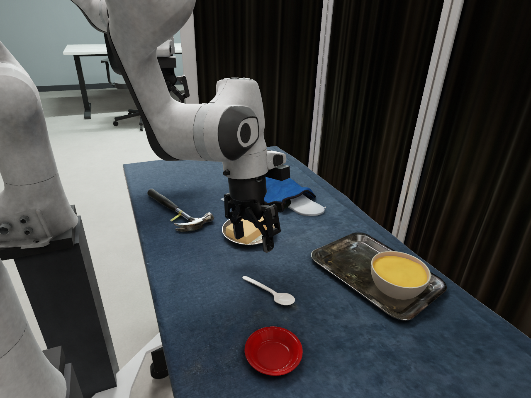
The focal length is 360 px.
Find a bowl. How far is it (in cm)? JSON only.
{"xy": [391, 269], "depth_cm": 76.0}
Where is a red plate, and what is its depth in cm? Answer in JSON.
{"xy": [275, 344], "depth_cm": 63.5}
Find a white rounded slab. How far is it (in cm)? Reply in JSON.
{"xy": [300, 205], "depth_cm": 106.6}
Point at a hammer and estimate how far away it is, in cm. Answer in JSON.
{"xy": [196, 225], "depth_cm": 94.3}
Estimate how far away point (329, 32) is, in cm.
127.7
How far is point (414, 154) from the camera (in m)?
0.982
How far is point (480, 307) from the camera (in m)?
0.730
